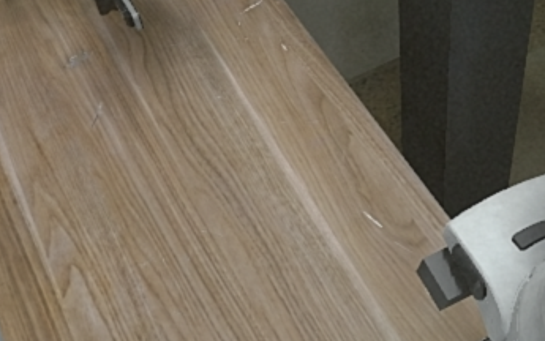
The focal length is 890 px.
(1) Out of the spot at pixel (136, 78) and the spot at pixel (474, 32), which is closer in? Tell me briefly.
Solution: That would be the spot at pixel (136, 78).
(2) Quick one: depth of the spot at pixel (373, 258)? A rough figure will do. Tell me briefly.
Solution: It's roughly 89 cm from the lens.
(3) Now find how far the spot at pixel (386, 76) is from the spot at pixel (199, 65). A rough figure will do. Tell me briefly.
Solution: Just about 117 cm.
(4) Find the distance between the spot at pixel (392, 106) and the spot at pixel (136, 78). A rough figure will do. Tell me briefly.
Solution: roughly 114 cm
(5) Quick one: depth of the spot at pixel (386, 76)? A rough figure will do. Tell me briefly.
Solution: 219 cm.
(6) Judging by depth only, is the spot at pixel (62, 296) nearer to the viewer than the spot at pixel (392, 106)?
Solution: yes
